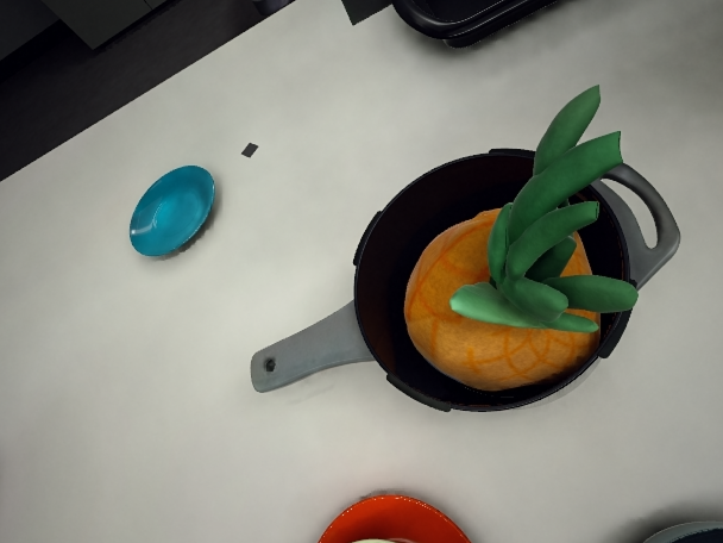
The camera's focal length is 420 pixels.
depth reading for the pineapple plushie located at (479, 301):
12.8cm.
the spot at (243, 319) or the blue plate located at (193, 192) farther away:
The blue plate located at (193, 192).
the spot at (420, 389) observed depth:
18.1cm.
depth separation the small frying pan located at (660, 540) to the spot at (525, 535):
3.2cm.
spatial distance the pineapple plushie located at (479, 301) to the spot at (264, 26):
49.6cm.
